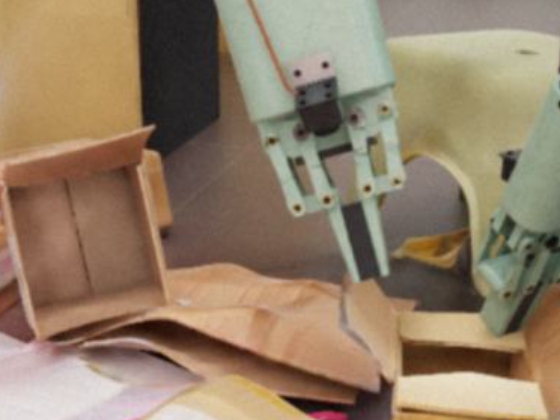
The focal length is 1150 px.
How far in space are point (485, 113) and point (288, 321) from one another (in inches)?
14.37

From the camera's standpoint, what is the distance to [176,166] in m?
1.68

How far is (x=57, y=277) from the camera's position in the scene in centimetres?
108.2

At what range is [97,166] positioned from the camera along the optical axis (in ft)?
3.34

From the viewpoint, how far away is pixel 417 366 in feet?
2.83

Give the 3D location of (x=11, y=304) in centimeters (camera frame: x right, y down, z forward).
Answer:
(-27.4, 9.7, 117.2)

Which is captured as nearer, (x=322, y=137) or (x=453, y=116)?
(x=322, y=137)

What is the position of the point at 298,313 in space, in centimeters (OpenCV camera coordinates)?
(1.7, 9.1, 100.6)

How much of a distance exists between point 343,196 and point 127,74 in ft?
1.10

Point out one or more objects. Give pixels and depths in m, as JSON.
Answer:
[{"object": "brown cardboard box", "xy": [50, 259], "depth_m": 1.079}]

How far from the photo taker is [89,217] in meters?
1.08

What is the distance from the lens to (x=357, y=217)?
0.73 metres

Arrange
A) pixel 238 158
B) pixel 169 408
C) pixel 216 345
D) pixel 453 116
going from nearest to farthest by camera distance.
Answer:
pixel 169 408, pixel 216 345, pixel 453 116, pixel 238 158

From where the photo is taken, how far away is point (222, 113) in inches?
79.34

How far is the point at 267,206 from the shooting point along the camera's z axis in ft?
4.89

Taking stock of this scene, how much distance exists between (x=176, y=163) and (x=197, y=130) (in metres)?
0.18

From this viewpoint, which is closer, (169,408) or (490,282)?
(169,408)

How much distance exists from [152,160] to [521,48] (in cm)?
44.7
